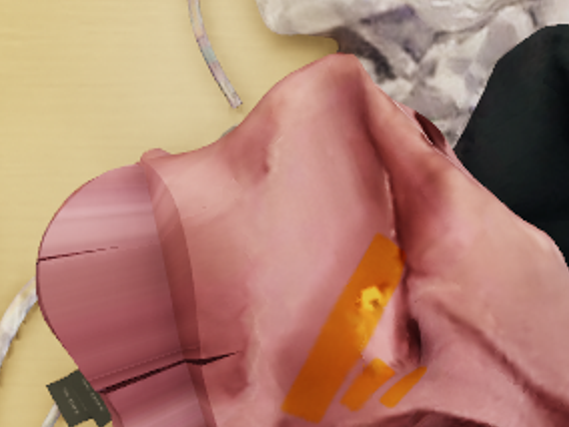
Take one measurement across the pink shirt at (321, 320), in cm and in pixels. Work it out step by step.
Actual size ≈ 12.2 cm
Opposite edges: (112, 418), (528, 224)
Size in the image = √((528 − 112)² + (418 − 224)²) = 459 px
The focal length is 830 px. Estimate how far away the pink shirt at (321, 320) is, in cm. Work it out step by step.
Distance = focal length × actual size / size in the image = 830 × 12.2 / 459 = 22.1 cm
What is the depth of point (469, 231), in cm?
21.5
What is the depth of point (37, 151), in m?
0.323
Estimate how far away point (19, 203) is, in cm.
32.4
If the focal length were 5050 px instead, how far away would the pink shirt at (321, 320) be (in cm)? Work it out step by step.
Distance = focal length × actual size / size in the image = 5050 × 12.2 / 459 = 134.2 cm
